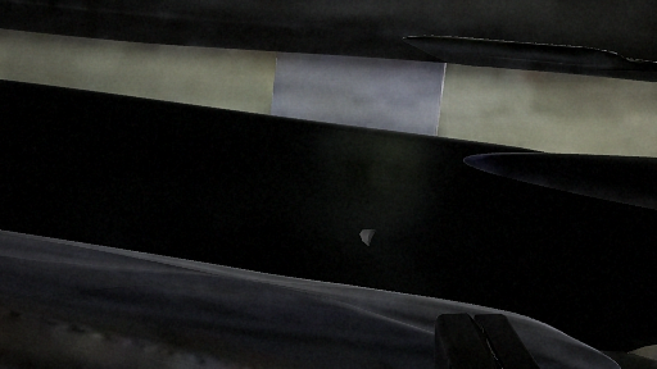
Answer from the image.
[INFO] less depth (point column 421, row 327 vs point column 588, row 287): point column 421, row 327
[INFO] nearer to lens (point column 578, row 132 / point column 653, row 21): point column 653, row 21
[INFO] point column 631, row 224 depth (from camera): 0.55 m
[INFO] viewer distance to point column 443, row 139: 0.58 m
[INFO] point column 489, row 274 depth value: 0.55 m
[INFO] true distance point column 578, row 132 to point column 421, row 327: 0.36 m
